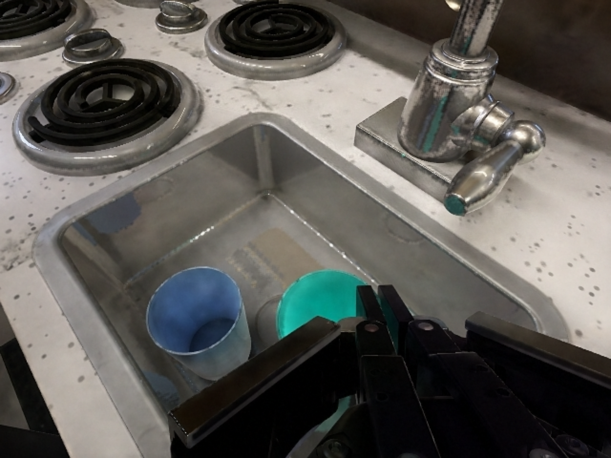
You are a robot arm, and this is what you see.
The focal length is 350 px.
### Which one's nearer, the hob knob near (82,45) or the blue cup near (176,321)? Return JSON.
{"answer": "blue cup"}

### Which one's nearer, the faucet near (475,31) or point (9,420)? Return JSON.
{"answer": "faucet near (475,31)"}

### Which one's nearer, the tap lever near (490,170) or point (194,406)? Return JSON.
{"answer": "point (194,406)"}

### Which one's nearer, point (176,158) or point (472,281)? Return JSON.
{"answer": "point (472,281)"}

